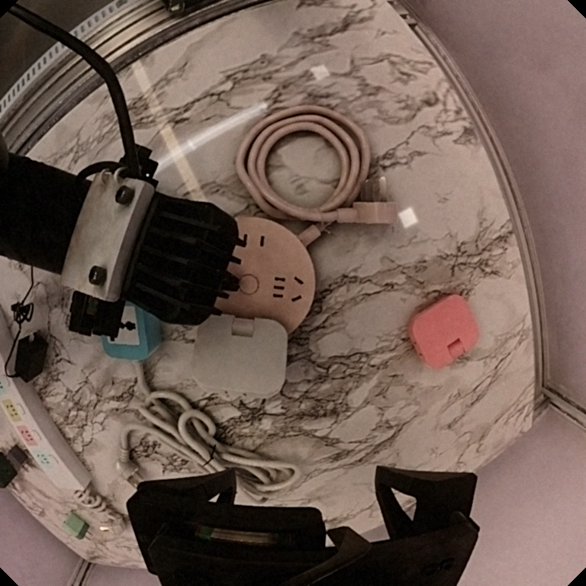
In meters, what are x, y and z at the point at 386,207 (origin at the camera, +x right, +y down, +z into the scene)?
(0.070, -0.064, 0.193)

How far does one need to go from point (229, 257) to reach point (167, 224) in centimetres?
2.2

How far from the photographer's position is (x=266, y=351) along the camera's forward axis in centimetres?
18.7

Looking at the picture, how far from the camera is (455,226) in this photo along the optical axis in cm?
23.8

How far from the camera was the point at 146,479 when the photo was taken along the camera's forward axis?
0.27 metres

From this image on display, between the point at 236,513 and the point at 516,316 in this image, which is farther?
the point at 516,316

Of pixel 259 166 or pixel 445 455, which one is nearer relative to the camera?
pixel 259 166

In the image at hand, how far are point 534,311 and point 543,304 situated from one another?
0.03 metres

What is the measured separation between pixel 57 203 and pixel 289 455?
1.008ft

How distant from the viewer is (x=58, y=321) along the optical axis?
227 mm

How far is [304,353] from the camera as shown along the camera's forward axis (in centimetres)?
25.0

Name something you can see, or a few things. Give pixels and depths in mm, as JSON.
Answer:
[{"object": "white power strip socket", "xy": [29, 404], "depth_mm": 218}, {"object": "pink flat plug adapter", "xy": [452, 324], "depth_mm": 230}, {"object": "round socket", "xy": [264, 266], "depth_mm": 205}, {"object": "black plug", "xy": [27, 367], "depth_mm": 199}, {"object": "white flat plug adapter", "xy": [220, 361], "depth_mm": 178}, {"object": "light green usb plug", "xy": [84, 525], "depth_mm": 284}]

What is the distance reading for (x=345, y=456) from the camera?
0.28 m

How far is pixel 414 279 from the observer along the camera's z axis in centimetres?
24.5

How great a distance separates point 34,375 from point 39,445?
0.12m

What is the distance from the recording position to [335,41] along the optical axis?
0.20 metres

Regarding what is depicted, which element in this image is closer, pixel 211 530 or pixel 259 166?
pixel 211 530

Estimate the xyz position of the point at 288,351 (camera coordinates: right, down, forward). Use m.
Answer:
(-0.004, 0.053, 0.248)
